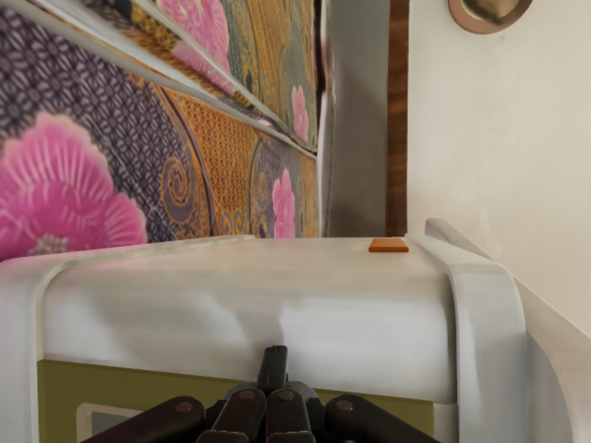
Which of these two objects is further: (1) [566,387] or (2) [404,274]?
(2) [404,274]

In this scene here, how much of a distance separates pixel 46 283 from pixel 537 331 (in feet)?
0.81

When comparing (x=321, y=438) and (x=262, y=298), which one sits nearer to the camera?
(x=321, y=438)

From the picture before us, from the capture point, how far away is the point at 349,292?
155 millimetres

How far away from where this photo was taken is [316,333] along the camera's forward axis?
154mm

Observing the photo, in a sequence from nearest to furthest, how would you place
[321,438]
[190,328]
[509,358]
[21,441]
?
[321,438], [509,358], [190,328], [21,441]

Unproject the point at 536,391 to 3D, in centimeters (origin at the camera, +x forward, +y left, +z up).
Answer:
(12.3, -8.7, -6.1)

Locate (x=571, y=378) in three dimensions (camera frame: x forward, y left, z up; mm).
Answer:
(105, -85, -49)

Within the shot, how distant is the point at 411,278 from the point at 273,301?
0.07 metres

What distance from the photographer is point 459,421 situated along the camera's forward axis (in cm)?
13.6

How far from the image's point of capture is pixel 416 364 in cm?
14.4

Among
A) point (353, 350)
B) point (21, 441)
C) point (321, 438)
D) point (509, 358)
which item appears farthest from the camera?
point (21, 441)

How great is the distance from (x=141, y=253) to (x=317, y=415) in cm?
21.8

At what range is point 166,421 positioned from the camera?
97 millimetres

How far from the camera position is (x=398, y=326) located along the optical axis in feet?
0.48

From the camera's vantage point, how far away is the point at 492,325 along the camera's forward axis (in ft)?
0.43

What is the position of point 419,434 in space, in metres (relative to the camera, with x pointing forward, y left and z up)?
(0.090, -0.033, -0.056)

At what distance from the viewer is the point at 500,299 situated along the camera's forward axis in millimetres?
133

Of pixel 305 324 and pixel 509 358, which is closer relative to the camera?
pixel 509 358

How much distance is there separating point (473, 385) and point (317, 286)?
73 millimetres

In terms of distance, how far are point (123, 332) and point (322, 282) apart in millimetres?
110

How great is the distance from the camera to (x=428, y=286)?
0.15 meters

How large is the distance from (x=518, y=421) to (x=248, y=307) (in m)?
0.12
